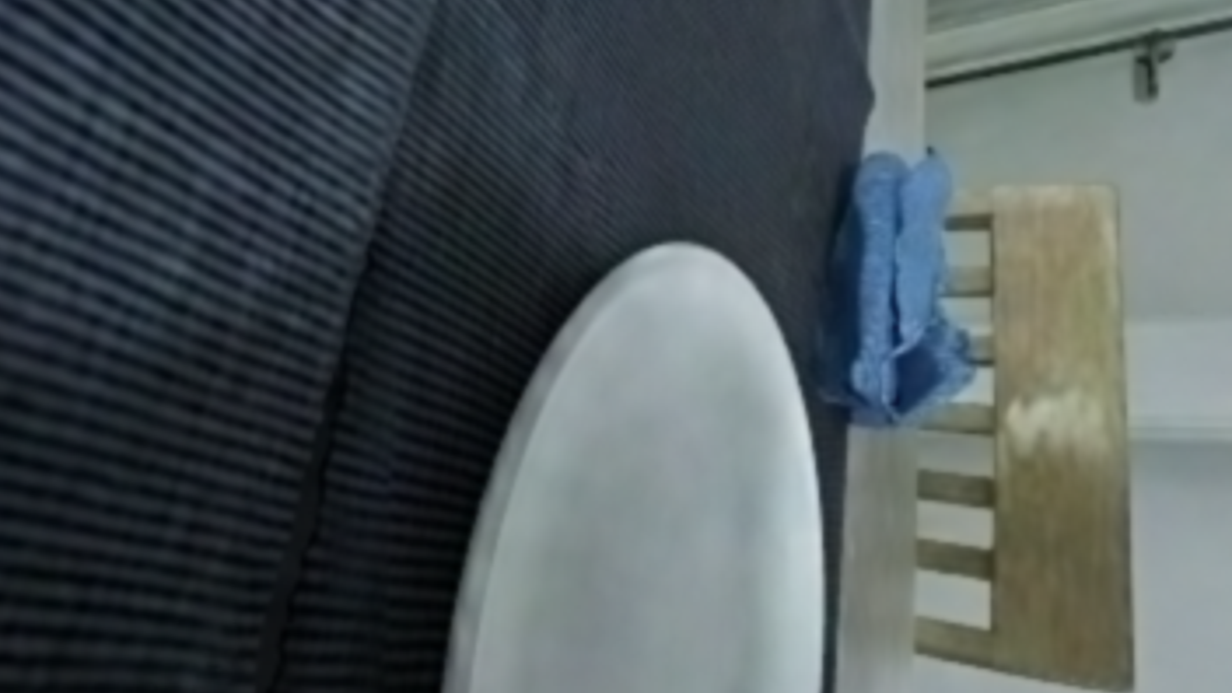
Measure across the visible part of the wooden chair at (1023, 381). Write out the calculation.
Physical size ≈ 41.7 cm
Edge pixels: (1023, 186), (1023, 675)
Size in the image = 675 - 186 = 489 px
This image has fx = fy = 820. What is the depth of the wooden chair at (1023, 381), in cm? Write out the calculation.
Depth = focal length × physical size / size in the image = 820 × 41.7 / 489 = 69.9 cm
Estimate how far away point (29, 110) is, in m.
0.090
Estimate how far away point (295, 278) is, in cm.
11.7
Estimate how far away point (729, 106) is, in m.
0.278
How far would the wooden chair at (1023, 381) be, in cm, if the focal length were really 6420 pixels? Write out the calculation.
Depth = focal length × physical size / size in the image = 6420 × 41.7 / 489 = 547.5 cm
